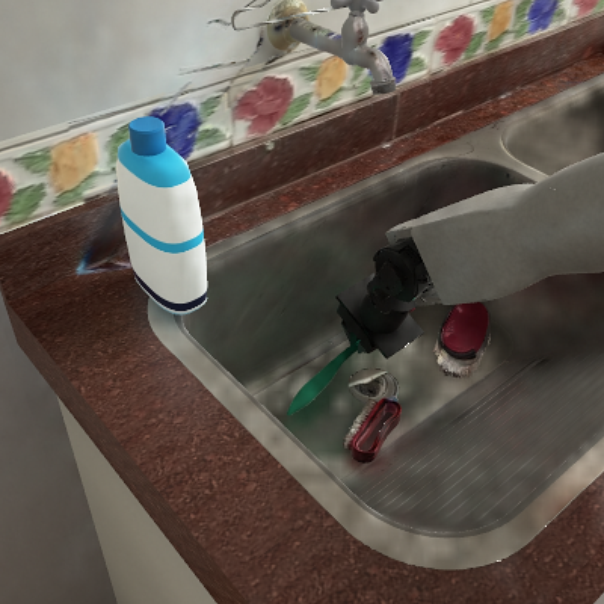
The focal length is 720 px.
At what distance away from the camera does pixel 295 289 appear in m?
0.933

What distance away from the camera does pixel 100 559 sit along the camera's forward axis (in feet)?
3.684

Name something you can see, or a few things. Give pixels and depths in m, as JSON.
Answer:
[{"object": "green long dish brush", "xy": [299, 402], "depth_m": 0.900}, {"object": "grey tap", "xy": [325, 41], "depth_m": 0.765}]

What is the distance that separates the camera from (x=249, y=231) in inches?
33.55

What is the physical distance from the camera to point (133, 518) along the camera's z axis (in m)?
0.825

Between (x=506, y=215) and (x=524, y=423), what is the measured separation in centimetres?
24.8

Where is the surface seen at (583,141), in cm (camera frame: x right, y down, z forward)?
(49.7, -28.4, 126.0)

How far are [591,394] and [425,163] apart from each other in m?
0.390

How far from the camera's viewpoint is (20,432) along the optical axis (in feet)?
2.860

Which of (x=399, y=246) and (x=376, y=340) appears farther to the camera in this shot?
(x=376, y=340)

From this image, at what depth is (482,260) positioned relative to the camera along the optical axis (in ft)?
2.248

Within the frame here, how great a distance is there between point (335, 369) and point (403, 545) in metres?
0.408

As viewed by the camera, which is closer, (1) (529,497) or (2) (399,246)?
(1) (529,497)

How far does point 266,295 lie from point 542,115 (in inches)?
21.81

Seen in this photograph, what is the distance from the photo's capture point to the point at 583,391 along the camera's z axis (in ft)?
2.560

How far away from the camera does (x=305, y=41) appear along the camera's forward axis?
789 millimetres

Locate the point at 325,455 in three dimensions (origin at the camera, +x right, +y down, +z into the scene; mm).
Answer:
(29, 189, 883)

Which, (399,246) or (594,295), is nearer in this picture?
(399,246)
